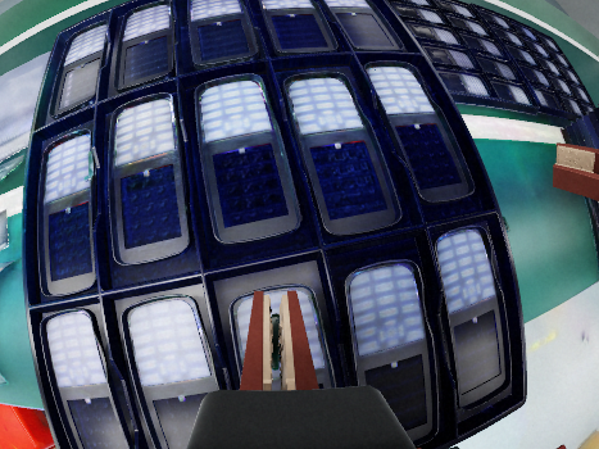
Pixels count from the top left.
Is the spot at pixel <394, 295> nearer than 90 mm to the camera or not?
No.
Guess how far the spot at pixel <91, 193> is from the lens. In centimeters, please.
15.8 cm or so.
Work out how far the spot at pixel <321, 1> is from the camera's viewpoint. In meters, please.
About 0.229 m from the camera.
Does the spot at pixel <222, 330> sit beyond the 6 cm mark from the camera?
Yes.
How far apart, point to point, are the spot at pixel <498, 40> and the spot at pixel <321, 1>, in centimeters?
56.7 cm or so.
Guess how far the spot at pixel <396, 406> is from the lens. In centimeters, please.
Around 15.0 cm.
